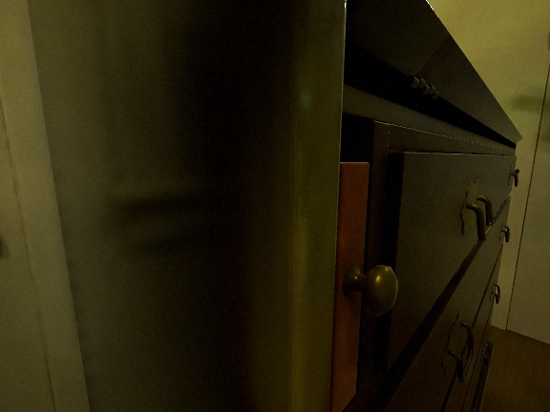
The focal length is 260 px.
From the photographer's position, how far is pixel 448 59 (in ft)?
0.400

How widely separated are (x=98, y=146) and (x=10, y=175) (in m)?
0.351

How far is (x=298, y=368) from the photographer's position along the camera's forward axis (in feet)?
0.228

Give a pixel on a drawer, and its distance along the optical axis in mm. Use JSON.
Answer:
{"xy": [418, 361], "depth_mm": 160}

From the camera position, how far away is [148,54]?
0.339 feet

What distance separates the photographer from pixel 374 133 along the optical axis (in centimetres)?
9.0

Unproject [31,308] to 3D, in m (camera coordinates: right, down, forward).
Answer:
(-0.409, 0.173, 0.416)

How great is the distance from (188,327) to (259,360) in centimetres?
4.7

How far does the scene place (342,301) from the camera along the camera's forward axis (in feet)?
0.287

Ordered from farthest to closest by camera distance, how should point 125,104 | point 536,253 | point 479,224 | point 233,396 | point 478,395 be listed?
1. point 536,253
2. point 478,395
3. point 479,224
4. point 125,104
5. point 233,396

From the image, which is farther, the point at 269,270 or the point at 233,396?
the point at 233,396

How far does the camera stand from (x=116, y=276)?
19.2 cm

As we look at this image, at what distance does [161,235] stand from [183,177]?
0.123 ft

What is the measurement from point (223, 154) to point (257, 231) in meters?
0.025

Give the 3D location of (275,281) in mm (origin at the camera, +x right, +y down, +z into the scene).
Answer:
(0, 20, 69)

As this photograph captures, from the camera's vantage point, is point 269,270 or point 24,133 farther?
point 24,133

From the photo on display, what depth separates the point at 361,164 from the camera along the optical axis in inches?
3.37

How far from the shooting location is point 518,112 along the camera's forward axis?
3.516 ft
